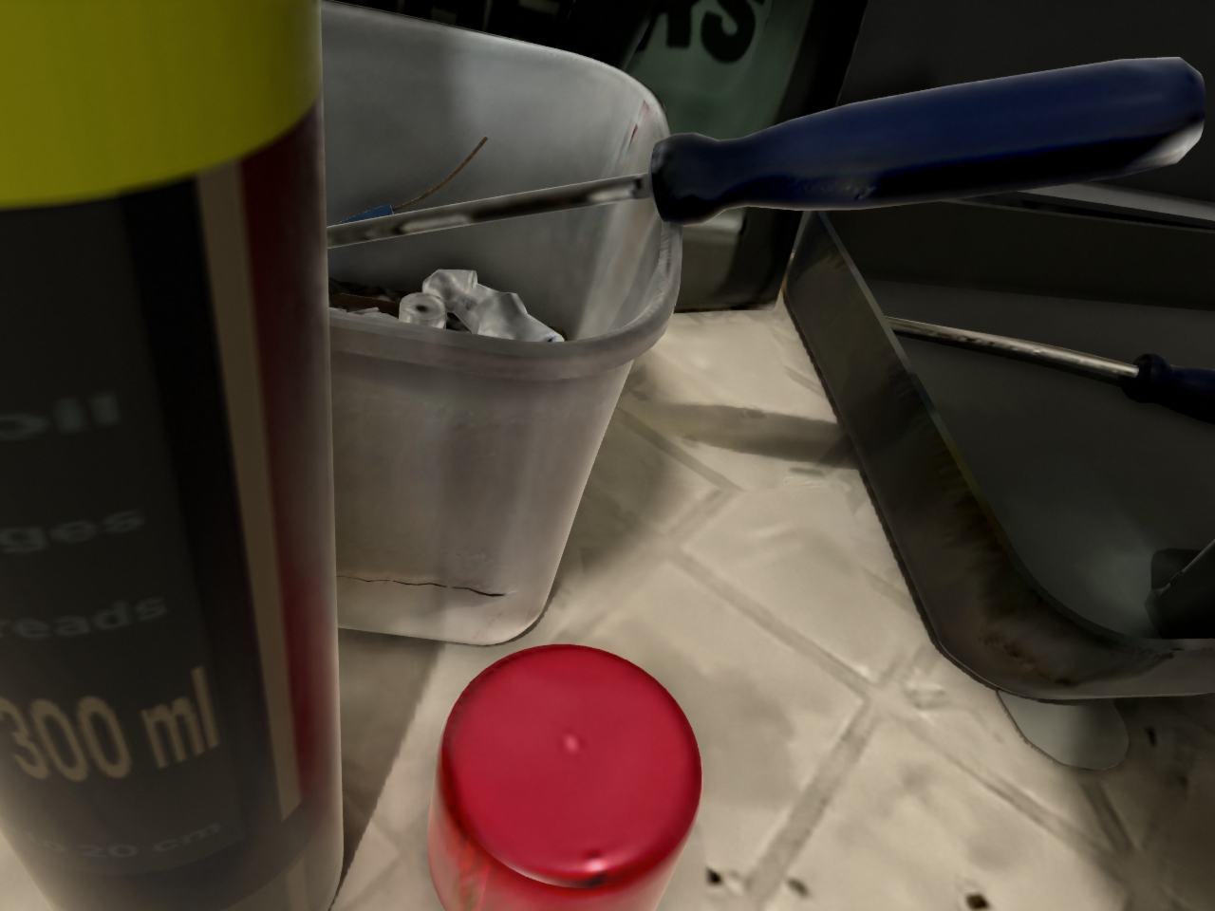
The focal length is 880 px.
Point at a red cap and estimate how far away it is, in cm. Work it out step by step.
Location: (571, 738)
Edges: (433, 777), (703, 777)
Apparent span = 703 - 433 = 270 px
Real span ≈ 5.4 cm
Distance from the camera = focal length * real span / apparent span = 880 * 5.4 / 270 = 17.6 cm
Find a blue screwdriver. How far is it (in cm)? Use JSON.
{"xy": [1174, 383], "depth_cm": 37.7}
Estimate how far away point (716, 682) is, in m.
0.247
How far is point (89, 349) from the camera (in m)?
0.067
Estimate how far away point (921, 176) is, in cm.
16.8
